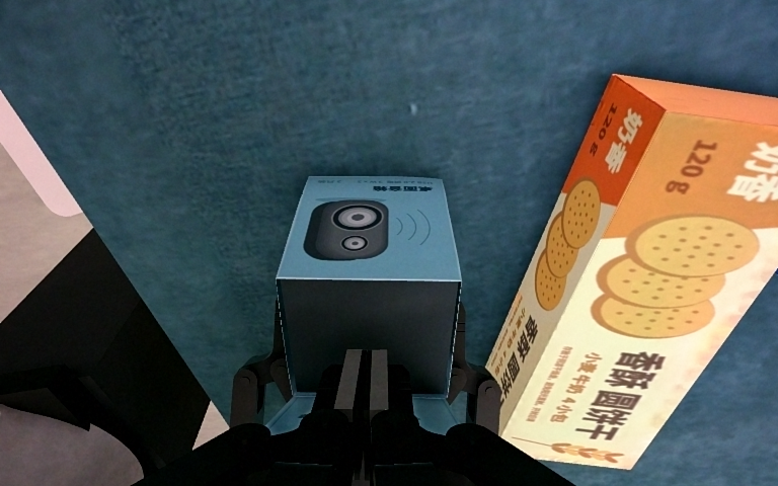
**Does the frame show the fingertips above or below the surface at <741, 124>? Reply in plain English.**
The fingertips appear below the surface at <741, 124> in the frame.

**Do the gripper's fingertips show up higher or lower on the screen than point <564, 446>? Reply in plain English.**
In the frame, the gripper's fingertips appear higher than point <564, 446>.

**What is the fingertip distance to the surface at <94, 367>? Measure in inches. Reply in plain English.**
Looks like 11.1 inches.

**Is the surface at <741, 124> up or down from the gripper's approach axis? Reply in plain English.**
In gripper coordinates, pointing straight at the surface at <741, 124> requires the gripper to move up.

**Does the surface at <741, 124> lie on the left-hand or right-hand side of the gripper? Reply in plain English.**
Looks like right.

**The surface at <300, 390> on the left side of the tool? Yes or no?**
Yes

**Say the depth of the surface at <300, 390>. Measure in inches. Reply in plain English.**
The camera is 8.6 inches from the surface at <300, 390>.

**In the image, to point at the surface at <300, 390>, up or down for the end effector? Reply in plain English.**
In the picture, down.

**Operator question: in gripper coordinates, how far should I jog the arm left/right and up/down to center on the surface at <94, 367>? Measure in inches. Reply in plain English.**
To center the surface at <94, 367> on the tool axis, the gripper moves 8.1 inches to the left and 3.5 inches down.

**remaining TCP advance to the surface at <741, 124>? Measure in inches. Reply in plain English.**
1.7 inches in the pointing direction.

